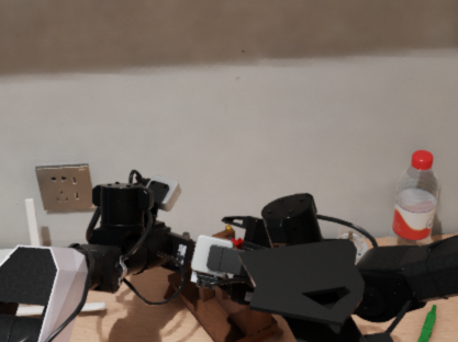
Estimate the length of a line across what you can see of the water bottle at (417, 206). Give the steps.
True size ≈ 5.9 cm
Endpoints: (395, 203), (434, 209)
Size in pixels = √((434 − 395)² + (209 − 203)²) = 39 px
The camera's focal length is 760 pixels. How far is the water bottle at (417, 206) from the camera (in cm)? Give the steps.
Depth = focal length × true size ÷ size in pixels = 760 × 5.9 ÷ 39 = 115.0 cm
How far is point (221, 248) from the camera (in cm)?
84.5
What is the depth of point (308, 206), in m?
0.79
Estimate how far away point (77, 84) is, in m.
1.13
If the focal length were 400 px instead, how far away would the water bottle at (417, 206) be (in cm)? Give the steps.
Depth = focal length × true size ÷ size in pixels = 400 × 5.9 ÷ 39 = 60.5 cm
